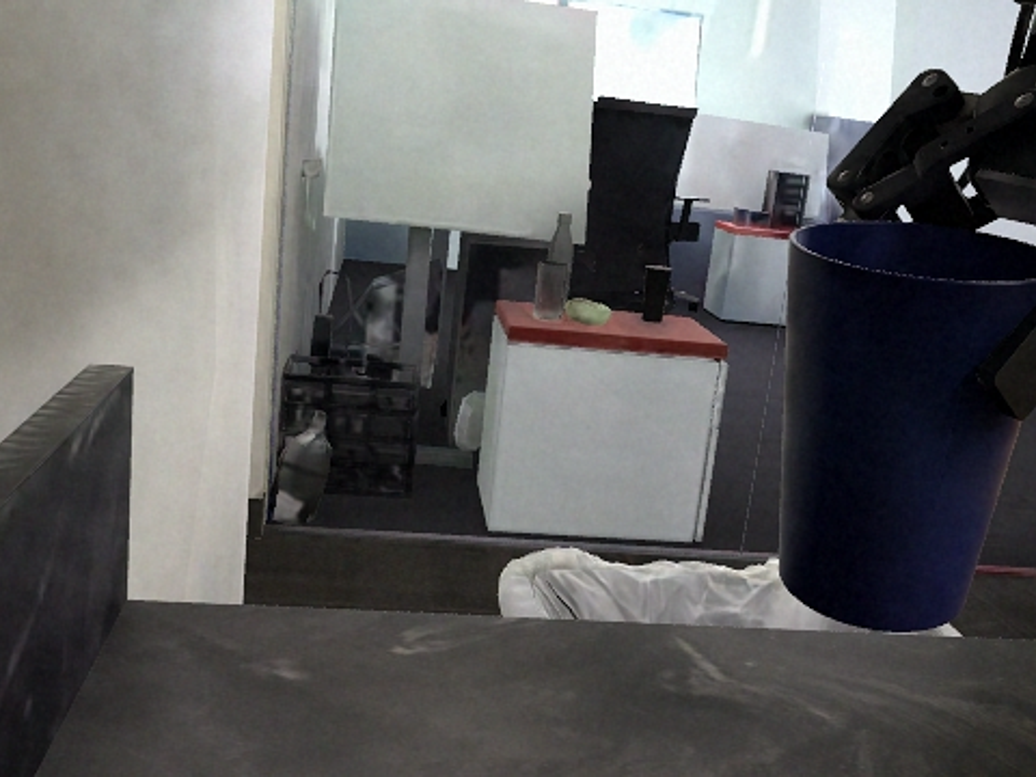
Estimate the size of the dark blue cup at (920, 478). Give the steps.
Real span: about 13.5 cm
Endpoints: (916, 632), (929, 224)
Apparent span = sqrt((929 - 916)^2 + (632 - 224)^2) = 408 px
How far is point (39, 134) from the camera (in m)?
0.34
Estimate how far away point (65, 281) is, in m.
0.38
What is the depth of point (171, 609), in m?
0.45
